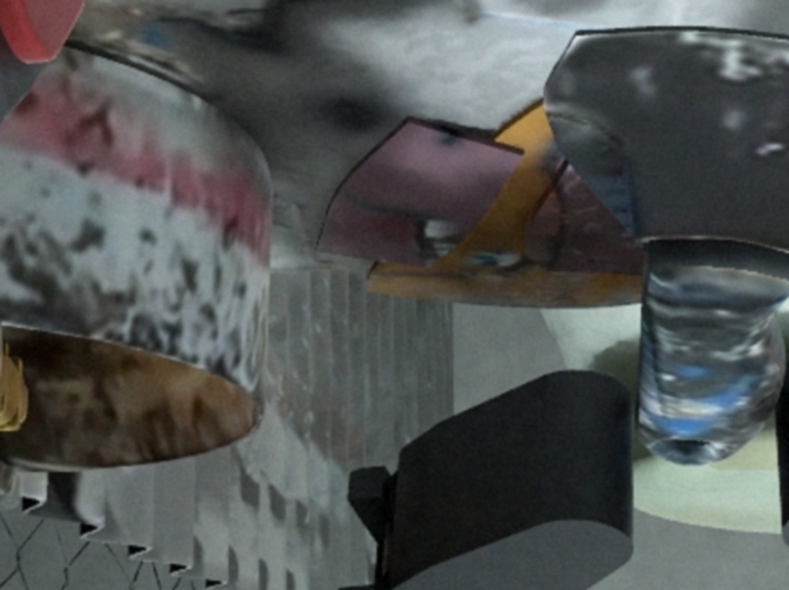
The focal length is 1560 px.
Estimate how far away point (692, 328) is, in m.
0.277
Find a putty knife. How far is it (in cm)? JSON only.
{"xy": [752, 118], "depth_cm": 21.9}
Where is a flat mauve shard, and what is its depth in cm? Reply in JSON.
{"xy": [448, 180], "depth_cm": 47.7}
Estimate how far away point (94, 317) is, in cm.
38.8
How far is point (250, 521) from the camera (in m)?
1.157
